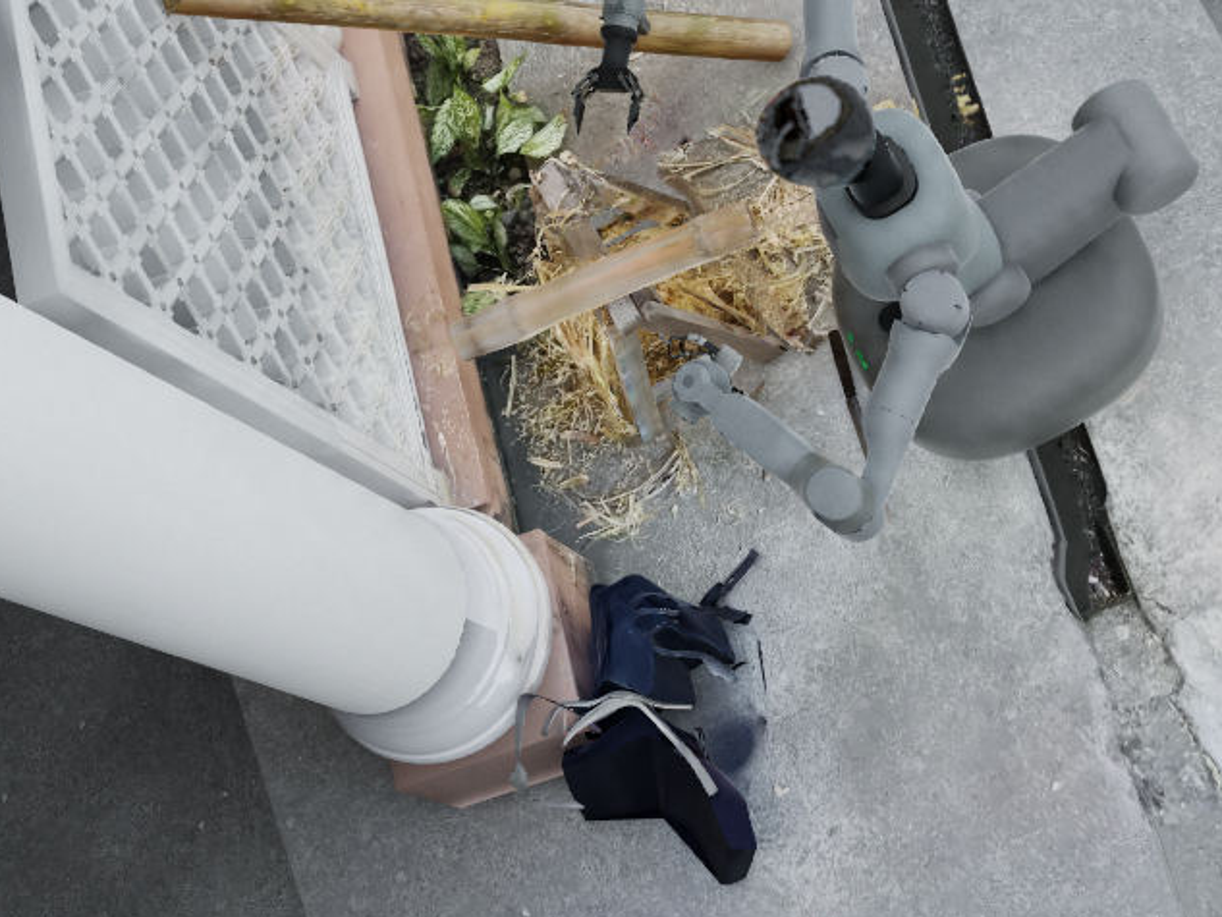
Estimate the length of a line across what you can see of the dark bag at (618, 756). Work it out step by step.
True span ≈ 46.5 cm
Edges: (515, 711), (748, 813)
Apparent span = sqrt((748 - 515)^2 + (813 - 711)^2) = 254 px
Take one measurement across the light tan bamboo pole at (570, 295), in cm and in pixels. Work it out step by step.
True span ≈ 60.4 cm
Edges: (455, 345), (754, 217)
Apparent span = sqrt((754 - 455)^2 + (345 - 217)^2) = 325 px
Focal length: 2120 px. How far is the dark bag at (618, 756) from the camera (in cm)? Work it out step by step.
Depth = focal length * true span / apparent span = 2120 * 46.5 / 254 = 388.1 cm
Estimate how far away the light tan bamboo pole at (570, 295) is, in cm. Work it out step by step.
Depth = focal length * true span / apparent span = 2120 * 60.4 / 325 = 394.0 cm
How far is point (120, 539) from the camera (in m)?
2.79
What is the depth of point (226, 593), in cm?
305.4
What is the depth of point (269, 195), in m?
3.93
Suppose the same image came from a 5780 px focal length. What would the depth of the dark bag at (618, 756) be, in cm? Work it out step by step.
Depth = focal length * true span / apparent span = 5780 * 46.5 / 254 = 1058.1 cm
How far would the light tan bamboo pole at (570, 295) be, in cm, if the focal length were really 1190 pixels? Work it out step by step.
Depth = focal length * true span / apparent span = 1190 * 60.4 / 325 = 221.2 cm
